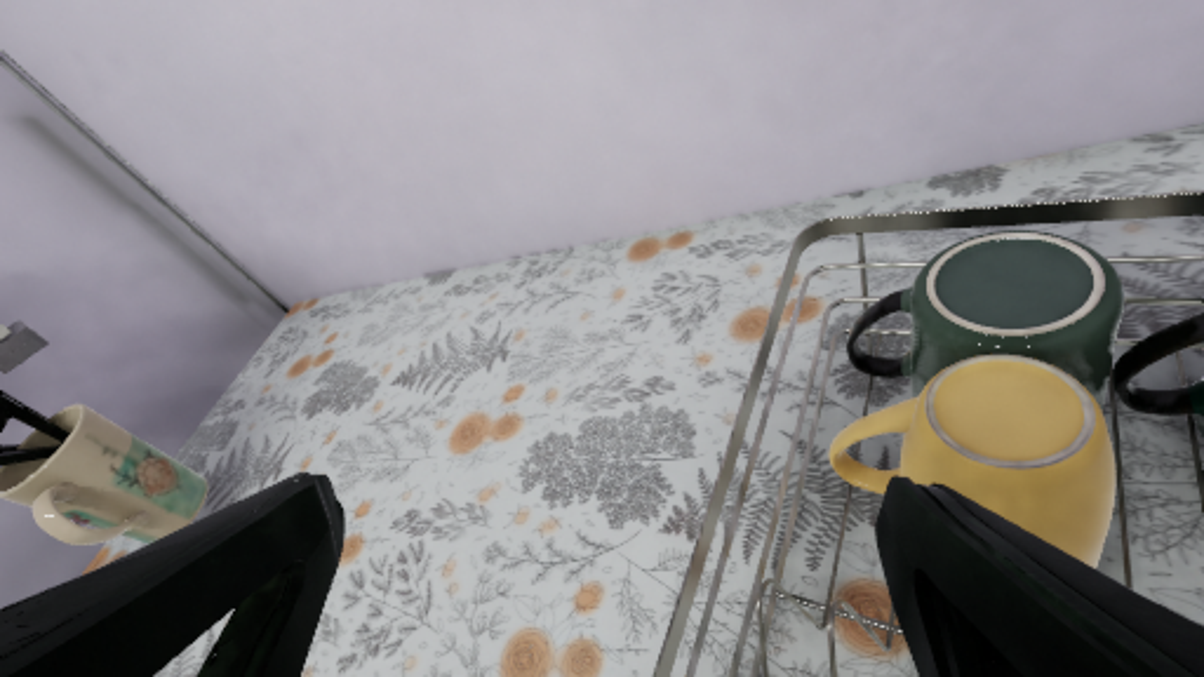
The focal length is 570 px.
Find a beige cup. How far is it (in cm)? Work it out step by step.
Position in the image: (121, 485)
Edge pixels: (68, 542), (133, 435)
Span in pixels = sqrt((133 - 68)^2 + (542 - 435)^2) = 125 px
Real span ≈ 10.8 cm
Depth = focal length * real span / span in pixels = 570 * 10.8 / 125 = 49.2 cm
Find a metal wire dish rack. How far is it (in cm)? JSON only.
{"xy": [1059, 215], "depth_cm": 30.1}
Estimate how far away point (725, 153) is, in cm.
54.1
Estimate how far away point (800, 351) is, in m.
0.444
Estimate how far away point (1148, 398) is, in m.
0.283
